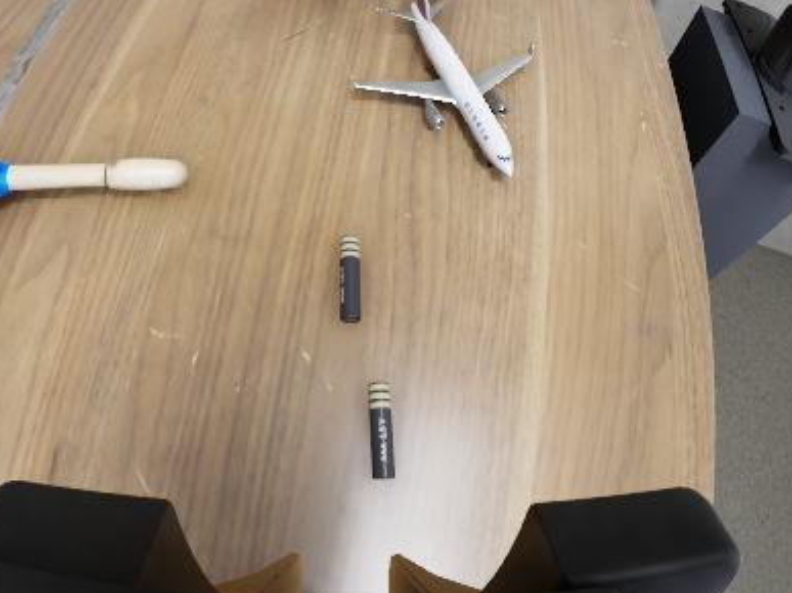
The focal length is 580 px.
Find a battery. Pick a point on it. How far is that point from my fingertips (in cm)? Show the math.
Where the fingertips would meet: at (345, 565), depth ≈ 14.8 cm
Battery: at (348, 311), depth ≈ 26.9 cm
Forward = object depth - fingertip depth = 26.9 - 14.8 = 12.1 cm
Right of the fingertips ≈ 0.5 cm
Down from the fingertips ≈ -6.5 cm
Distance = sqrt(forward^2 + right^2 + down^2) = sqrt(12.1^2 + 0.5^2 + (-6.5)^2) = 13.7 cm
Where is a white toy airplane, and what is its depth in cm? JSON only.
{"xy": [481, 127], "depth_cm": 30.5}
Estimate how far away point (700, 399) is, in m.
0.262
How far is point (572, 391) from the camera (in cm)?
26.5
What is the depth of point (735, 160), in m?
0.403
